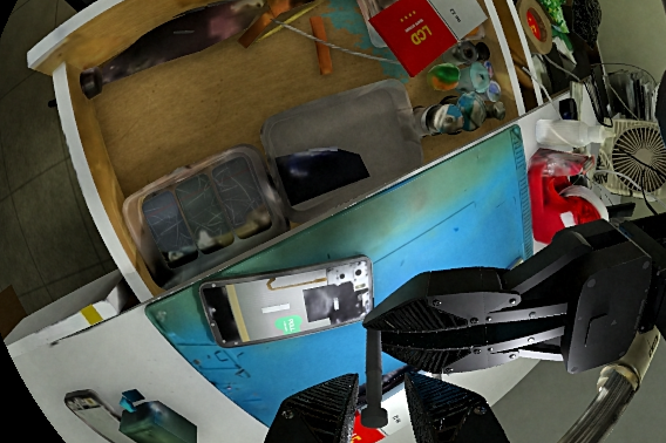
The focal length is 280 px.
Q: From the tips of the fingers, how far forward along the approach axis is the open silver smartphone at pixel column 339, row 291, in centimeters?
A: 10.5 centimeters
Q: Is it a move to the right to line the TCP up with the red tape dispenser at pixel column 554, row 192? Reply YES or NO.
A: YES
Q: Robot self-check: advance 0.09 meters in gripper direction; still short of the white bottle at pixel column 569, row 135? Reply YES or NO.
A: YES
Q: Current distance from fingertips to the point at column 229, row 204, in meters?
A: 0.221 meters
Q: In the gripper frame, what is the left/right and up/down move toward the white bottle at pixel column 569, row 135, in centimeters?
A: 25.5 centimeters to the right / 19.4 centimeters up
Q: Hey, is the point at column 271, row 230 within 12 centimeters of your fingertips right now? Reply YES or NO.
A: NO
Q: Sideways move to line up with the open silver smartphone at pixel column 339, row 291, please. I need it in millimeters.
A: 35 millimeters to the left
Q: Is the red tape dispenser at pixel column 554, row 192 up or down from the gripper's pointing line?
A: up
